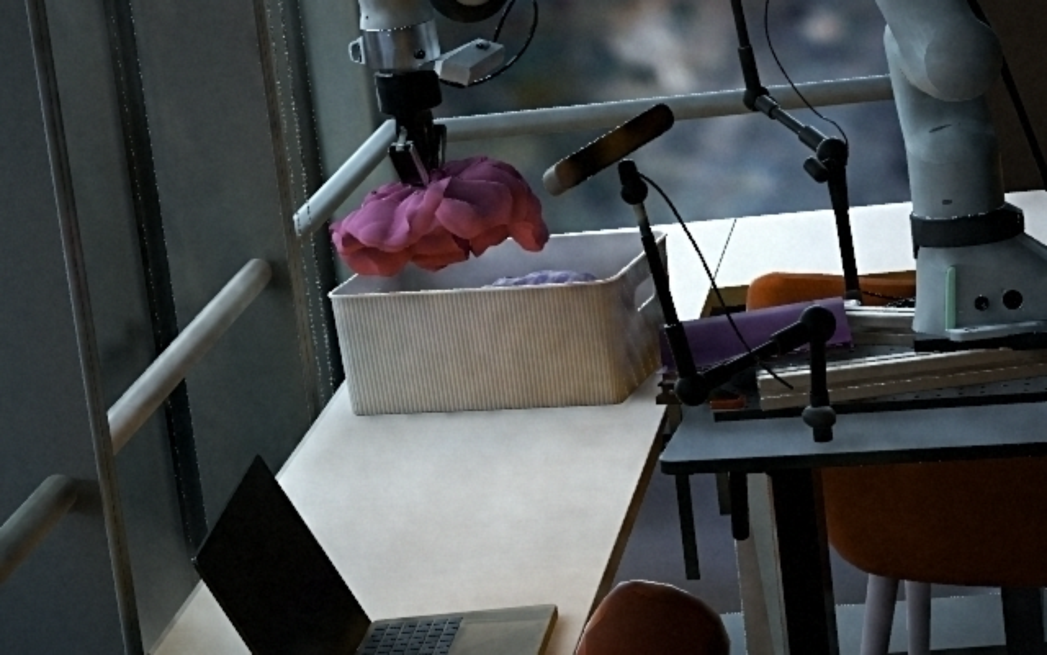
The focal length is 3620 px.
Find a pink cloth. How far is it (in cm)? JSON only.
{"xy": [388, 233], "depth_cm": 421.5}
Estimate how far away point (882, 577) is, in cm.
512.5
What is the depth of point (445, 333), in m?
4.505
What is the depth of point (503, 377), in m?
4.501
